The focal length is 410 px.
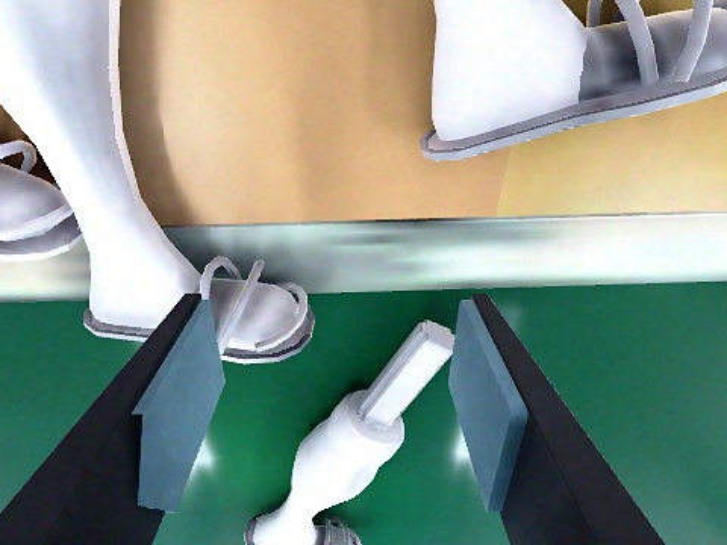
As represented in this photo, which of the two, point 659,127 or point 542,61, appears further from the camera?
point 659,127

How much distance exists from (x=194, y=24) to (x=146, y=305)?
3.68 inches

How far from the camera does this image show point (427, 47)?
127 mm

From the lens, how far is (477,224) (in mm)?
164

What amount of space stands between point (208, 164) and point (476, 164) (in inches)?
3.80

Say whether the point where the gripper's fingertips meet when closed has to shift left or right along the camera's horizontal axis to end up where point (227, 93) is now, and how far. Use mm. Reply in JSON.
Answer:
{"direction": "left", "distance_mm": 37}

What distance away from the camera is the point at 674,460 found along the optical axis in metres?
0.291

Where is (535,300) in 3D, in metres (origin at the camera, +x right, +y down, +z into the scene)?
(0.082, 0.013, 0.198)

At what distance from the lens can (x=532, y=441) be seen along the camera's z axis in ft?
0.231

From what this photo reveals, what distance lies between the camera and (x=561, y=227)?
16.7 centimetres

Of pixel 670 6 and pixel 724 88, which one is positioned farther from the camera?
pixel 670 6

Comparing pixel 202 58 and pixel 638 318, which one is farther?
pixel 638 318

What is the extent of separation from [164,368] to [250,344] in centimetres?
6.6

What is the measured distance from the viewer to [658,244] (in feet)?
0.570

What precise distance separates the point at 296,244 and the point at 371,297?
4.7cm

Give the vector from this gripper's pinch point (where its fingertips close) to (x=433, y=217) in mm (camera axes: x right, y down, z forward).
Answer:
(35, -41, 51)

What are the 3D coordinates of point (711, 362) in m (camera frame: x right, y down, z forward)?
(0.190, 0.049, 0.231)

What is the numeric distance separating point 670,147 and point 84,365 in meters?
0.278

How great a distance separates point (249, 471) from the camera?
0.906 ft

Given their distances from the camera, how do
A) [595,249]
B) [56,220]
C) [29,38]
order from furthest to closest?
1. [595,249]
2. [56,220]
3. [29,38]

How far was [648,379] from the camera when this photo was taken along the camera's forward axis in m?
0.237

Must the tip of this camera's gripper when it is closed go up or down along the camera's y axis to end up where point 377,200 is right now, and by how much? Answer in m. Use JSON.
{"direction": "up", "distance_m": 0.047}

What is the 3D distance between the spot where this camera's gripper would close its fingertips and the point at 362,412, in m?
0.109

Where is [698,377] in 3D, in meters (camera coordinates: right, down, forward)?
(0.189, 0.059, 0.238)

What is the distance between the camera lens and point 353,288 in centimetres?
17.9

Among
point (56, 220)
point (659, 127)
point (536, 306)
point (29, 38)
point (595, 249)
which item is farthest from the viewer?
point (536, 306)

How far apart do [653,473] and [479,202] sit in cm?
27.4
